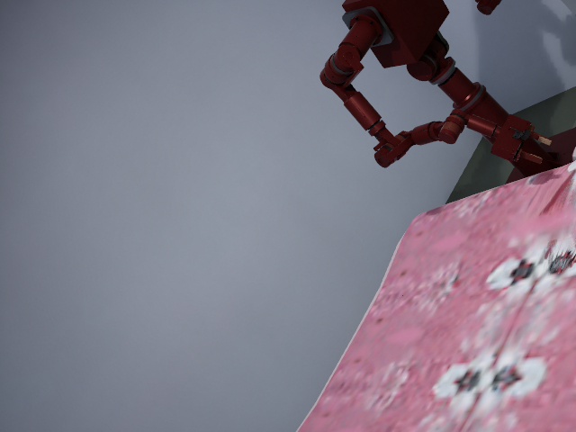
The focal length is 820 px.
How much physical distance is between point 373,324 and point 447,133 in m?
0.808

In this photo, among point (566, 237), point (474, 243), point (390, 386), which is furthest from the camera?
point (474, 243)

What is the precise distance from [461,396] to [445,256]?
73.6cm

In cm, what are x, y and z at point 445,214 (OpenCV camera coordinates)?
(59.4, -0.5, 309.1)

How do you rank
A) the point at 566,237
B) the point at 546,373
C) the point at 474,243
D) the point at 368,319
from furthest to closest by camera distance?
the point at 368,319 > the point at 474,243 > the point at 566,237 > the point at 546,373

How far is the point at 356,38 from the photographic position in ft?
9.273

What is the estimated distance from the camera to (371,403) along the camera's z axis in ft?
8.655

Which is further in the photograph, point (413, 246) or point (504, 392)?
point (413, 246)

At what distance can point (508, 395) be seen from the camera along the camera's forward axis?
6.937ft

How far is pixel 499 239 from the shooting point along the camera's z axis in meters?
2.688

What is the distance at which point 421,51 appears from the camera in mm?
2983

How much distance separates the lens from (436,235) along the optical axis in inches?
120.42

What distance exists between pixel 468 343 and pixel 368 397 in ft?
1.396

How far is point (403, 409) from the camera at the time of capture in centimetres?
245.7

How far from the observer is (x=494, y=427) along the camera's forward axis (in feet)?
6.748

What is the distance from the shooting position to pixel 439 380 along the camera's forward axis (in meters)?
2.417

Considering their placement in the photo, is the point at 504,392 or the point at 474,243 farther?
the point at 474,243

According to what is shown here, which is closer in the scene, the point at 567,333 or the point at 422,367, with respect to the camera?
the point at 567,333

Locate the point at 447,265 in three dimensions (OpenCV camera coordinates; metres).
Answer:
(0.556, 0.174, 2.862)

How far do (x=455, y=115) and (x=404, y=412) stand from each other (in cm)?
94.0

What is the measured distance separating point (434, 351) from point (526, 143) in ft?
3.490

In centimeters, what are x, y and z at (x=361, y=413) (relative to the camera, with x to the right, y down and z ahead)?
(23.5, 63.4, 263.9)

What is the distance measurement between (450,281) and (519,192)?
378mm
